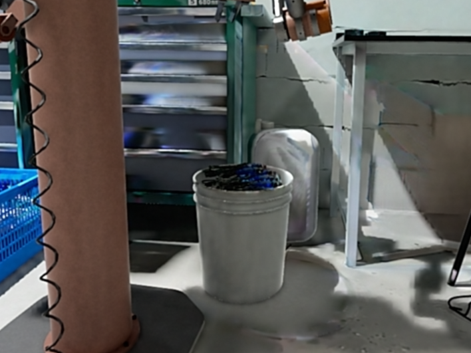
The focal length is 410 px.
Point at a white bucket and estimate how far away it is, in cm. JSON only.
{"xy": [230, 235], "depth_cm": 111.1}
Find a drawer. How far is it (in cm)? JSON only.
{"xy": [195, 60], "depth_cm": 139.1}
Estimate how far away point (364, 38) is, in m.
1.186
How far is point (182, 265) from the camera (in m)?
1.366
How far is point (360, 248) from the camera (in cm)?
150.2
